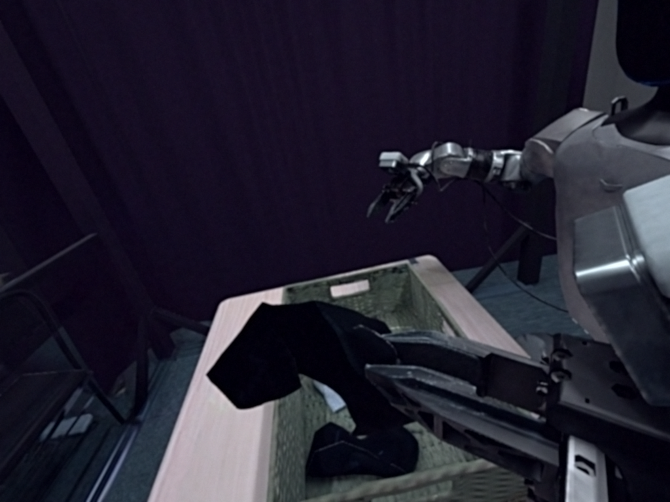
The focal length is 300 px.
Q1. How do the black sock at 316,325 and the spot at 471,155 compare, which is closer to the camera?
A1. Looks like the black sock at 316,325.

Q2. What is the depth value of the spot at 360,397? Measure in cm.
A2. Depth: 22.2 cm.

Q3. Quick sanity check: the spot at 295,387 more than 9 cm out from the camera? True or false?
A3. true

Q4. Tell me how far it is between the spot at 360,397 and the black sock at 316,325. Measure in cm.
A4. My estimate is 8.1 cm.

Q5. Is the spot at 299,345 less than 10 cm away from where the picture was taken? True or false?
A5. false

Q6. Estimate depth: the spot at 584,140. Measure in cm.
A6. Approximately 35.1 cm.

